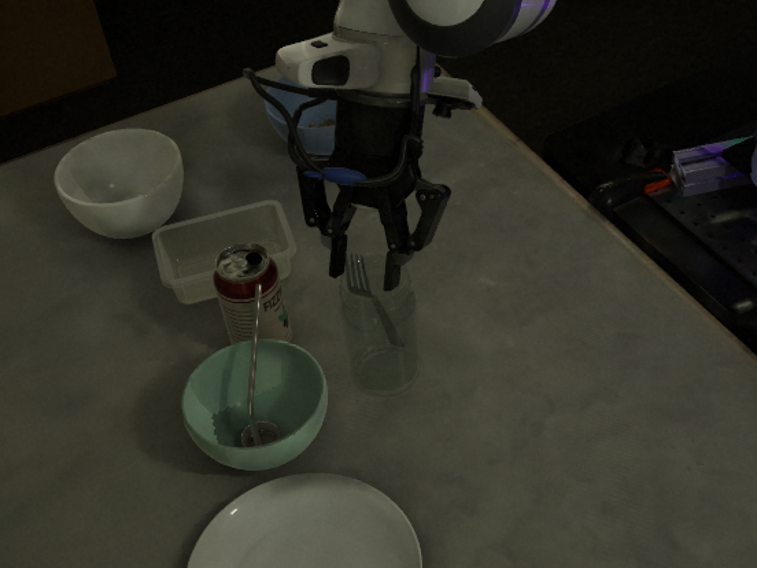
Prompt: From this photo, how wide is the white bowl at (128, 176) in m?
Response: Best guess: 0.144 meters.

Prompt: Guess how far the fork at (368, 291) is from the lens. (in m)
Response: Estimated at 0.974 meters.

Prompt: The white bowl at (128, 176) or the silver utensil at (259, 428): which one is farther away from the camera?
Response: Probably the white bowl.

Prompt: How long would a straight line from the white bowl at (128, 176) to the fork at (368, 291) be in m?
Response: Around 0.504 meters, point to point.

